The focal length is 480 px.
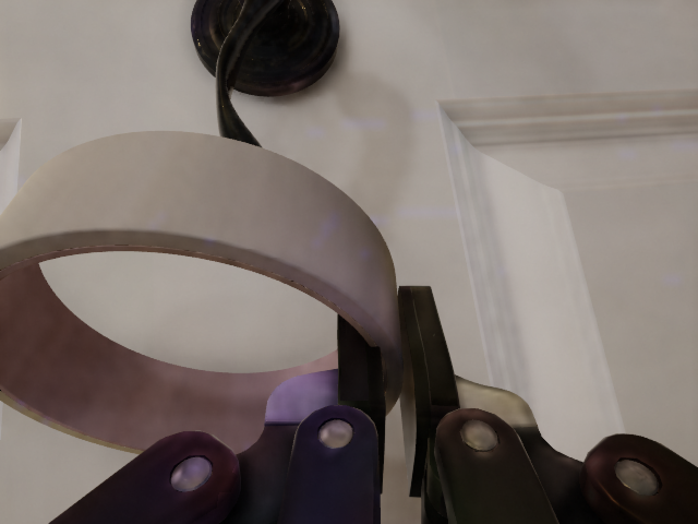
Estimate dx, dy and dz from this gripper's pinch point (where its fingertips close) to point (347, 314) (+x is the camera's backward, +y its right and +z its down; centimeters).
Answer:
(3.2, -0.8, -0.6)

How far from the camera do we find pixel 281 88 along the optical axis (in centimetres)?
20.2

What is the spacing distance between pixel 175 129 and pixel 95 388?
0.380 feet

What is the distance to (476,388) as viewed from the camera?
8.3 centimetres

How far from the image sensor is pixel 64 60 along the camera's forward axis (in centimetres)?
20.0

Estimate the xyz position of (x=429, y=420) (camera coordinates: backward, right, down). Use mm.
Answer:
(-74, 12, 24)

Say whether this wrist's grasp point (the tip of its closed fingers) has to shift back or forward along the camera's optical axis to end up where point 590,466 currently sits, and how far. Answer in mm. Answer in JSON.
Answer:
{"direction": "back", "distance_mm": 49}

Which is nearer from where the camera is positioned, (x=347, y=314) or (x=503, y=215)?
(x=347, y=314)

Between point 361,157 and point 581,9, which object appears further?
point 581,9

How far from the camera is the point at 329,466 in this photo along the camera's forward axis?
6.1cm

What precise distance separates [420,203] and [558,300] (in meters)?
0.071

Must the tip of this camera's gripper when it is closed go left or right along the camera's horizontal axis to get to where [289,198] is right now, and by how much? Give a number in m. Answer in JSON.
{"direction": "left", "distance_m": 0.018}

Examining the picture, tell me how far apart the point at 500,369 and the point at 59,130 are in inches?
7.85

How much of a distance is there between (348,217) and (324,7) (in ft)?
0.540

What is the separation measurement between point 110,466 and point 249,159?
13.3cm

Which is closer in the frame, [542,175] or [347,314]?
[347,314]

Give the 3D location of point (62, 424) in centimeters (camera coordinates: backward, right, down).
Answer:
(-10.9, -6.6, 3.7)

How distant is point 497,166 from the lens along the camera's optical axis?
0.715 feet

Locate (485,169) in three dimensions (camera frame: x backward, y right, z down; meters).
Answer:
(-0.219, 0.063, -0.042)

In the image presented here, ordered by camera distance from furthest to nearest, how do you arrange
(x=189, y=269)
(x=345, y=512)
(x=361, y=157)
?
(x=361, y=157)
(x=189, y=269)
(x=345, y=512)

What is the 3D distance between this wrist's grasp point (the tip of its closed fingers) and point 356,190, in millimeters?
98

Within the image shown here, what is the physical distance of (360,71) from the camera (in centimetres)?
21.4

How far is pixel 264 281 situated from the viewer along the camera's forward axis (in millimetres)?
183

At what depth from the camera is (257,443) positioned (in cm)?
7.0

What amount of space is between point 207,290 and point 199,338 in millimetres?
18

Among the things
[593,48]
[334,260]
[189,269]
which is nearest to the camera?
[334,260]

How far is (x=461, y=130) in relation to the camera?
0.219 meters
